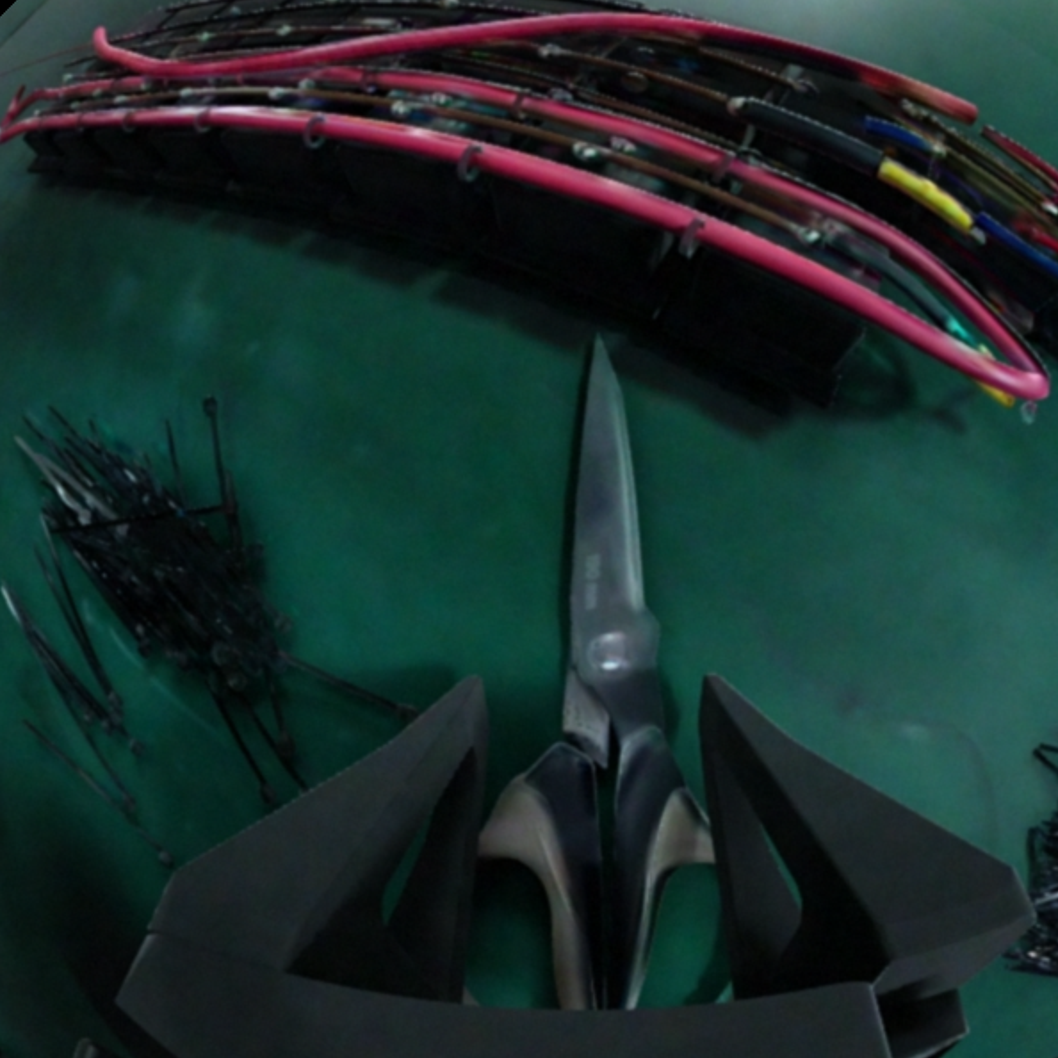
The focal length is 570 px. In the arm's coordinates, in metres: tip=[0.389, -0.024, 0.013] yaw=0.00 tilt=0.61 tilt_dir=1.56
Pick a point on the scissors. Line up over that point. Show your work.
Scissors: at (620, 667)
Where the gripper would land: (592, 694)
Error right in the image ≈ 0.006 m
Error up in the image ≈ 0.006 m
Image right, in the arm's axes = (cos(yaw), sin(yaw)) = (cos(0.00), sin(0.00)) = (1.000, 0.000)
Image up, in the arm's axes = (-sin(yaw), cos(yaw)) = (0.000, 1.000)
Move = error right * image right + error up * image up = 0.006 * (1.000, 0.000) + 0.006 * (0.000, 1.000) = (0.006, 0.006) m
New position = tip + move = (0.389, -0.024) + (0.006, 0.006) = (0.395, -0.018) m
Distance to move = sqrt(0.006^2 + 0.006^2) = 0.008 m
Lined up before moving (within 0.02 m)? 0.008 < 0.02, so yes
